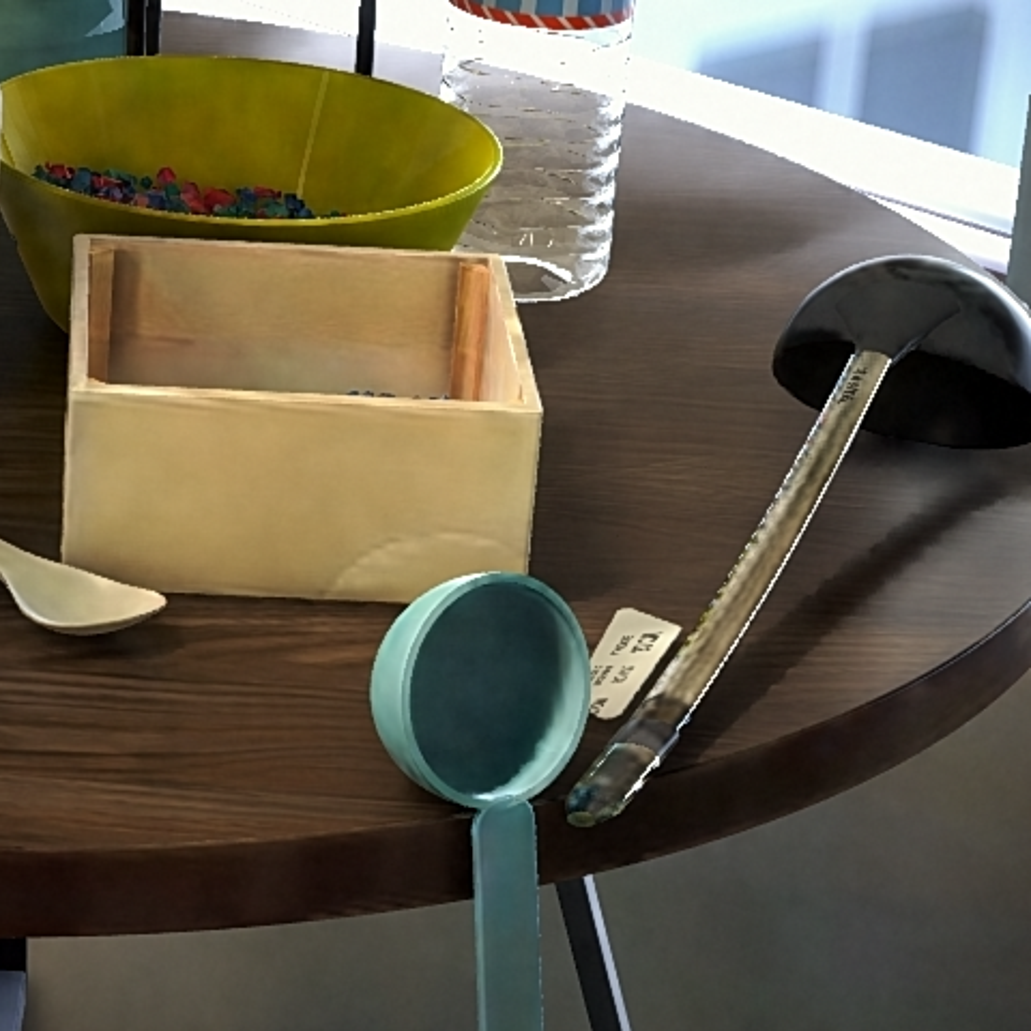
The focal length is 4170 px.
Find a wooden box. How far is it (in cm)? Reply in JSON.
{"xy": [340, 484], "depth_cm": 117.1}
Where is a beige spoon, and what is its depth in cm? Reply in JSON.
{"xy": [35, 593], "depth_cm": 116.3}
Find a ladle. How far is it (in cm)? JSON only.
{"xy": [847, 353], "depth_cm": 133.2}
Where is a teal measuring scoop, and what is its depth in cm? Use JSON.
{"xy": [518, 709], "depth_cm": 109.3}
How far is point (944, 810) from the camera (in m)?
1.945
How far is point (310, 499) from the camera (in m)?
1.172
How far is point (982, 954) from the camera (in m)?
1.951
